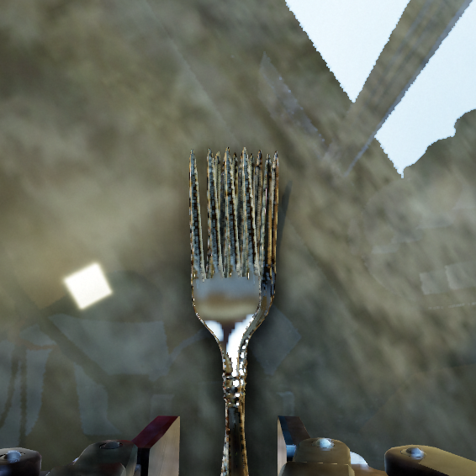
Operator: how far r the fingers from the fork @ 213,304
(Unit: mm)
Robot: Around 48 mm
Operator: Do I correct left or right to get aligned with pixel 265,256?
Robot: Right
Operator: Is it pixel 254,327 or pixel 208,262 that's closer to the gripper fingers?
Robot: Pixel 254,327
